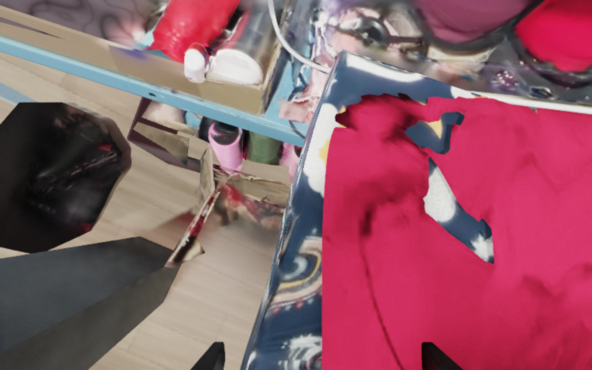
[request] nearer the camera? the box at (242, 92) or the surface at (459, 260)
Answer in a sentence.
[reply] Checking the box at (242, 92) against the surface at (459, 260), the one with less depth is the surface at (459, 260).
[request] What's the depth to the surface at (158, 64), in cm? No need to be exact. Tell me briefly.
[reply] The depth of the surface at (158, 64) is 27 centimetres.
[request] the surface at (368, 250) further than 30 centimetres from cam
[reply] No
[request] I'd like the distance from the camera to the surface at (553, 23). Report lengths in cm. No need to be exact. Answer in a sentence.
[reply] In this image, the depth of the surface at (553, 23) is roughly 23 centimetres.
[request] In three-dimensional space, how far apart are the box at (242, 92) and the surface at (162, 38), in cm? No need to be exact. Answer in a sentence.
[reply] The box at (242, 92) and the surface at (162, 38) sit about 8 centimetres from each other.
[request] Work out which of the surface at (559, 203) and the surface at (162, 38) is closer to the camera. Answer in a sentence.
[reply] Of the two, the surface at (559, 203) and the surface at (162, 38), the one nearest the camera is the surface at (559, 203).
